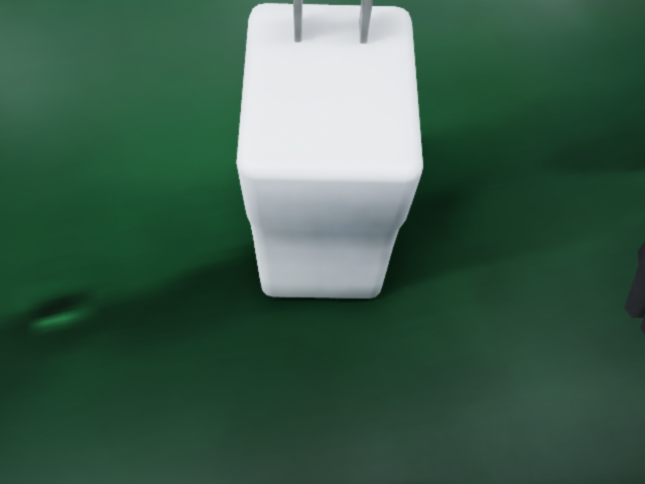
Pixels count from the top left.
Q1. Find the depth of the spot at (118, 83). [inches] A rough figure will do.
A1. ~7 in

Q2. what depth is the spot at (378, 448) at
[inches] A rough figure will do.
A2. ~6 in

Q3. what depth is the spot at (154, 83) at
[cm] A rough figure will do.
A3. ~19 cm

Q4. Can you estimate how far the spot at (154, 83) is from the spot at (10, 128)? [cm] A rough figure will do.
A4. ~5 cm

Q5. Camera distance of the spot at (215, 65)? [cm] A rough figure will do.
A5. ~19 cm

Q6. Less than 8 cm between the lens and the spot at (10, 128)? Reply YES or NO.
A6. NO

